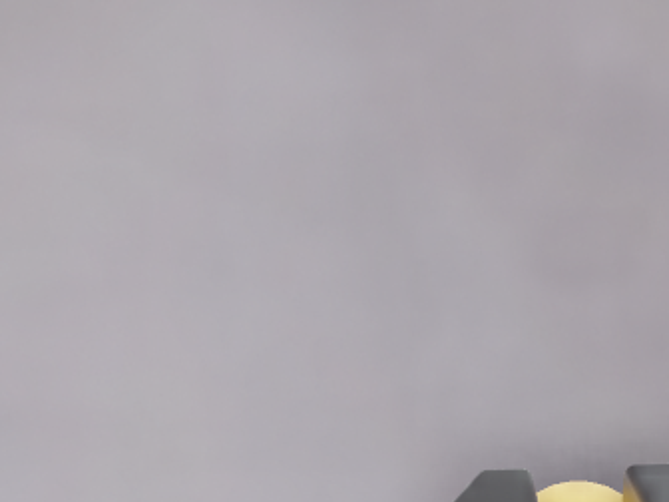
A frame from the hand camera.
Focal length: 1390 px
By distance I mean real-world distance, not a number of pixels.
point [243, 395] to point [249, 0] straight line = 39 millimetres
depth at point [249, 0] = 137 millimetres
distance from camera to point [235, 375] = 138 millimetres
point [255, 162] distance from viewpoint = 137 millimetres
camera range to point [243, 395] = 138 millimetres
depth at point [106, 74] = 138 millimetres
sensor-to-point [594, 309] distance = 135 millimetres
